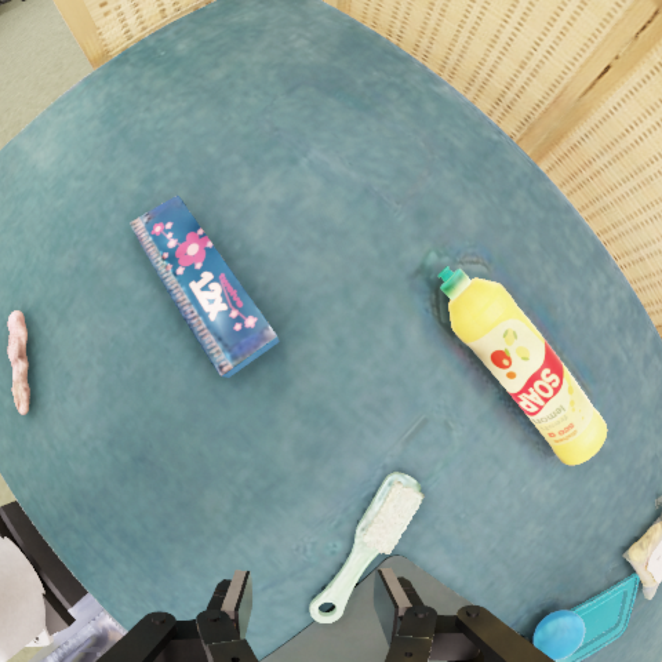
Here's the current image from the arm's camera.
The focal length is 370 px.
The gap from the gripper tips to the blue ball near 557,639 is around 349 millimeters.
Measured from the fingertips, the lumpy pink stick near 19,373 is 332 millimeters away.
To bring the tool in line with the dark blue box near 214,316, nudge it left.
The gripper is lined up with the yellow bottle near 505,352 once it moves 161 millimeters to the right and 118 millimeters up.
To point right at the spot at pixel 407,135, I need to shift 111 millimeters to the right and 356 millimeters up.
The gripper is lined up with the spot at pixel 330,181 once it moves 24 millimeters to the right and 290 millimeters up.
Getting the TCP in line with the spot at pixel 31,603 takes 292 millimeters to the left and 156 millimeters down.
Measured sideways from the fingers, the position of the light green brush near 395,513 is 74 millimeters to the right.
